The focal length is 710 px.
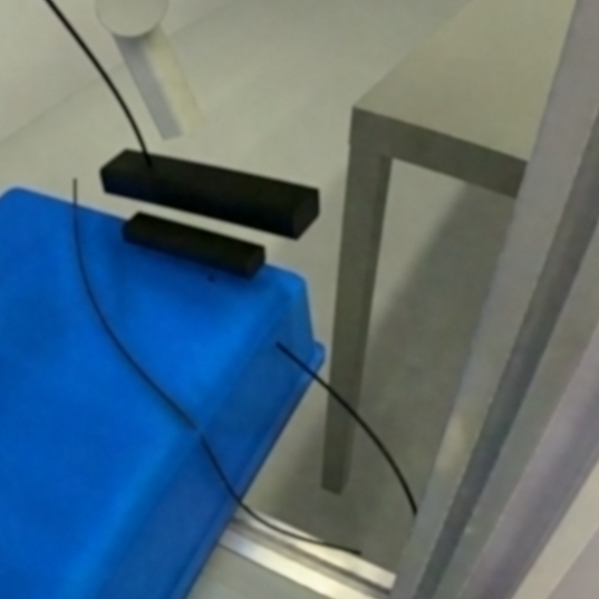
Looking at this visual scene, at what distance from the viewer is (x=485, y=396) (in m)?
0.20

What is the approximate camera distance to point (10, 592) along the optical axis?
10.65 inches

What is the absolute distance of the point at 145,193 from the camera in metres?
0.41

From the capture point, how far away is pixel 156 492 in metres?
0.31

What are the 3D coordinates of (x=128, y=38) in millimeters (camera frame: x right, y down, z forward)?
(-92, -138, 352)

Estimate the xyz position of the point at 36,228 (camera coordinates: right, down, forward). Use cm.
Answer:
(-17.5, -5.1, 44.9)

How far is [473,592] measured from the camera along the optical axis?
33.7cm

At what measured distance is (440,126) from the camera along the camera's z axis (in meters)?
0.70

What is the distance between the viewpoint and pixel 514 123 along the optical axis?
72.1cm

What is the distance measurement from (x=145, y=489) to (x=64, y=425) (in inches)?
2.31

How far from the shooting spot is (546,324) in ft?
0.61

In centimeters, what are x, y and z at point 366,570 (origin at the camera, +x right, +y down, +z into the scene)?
(3.5, 14.7, 36.2)

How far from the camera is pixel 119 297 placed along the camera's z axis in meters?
0.40
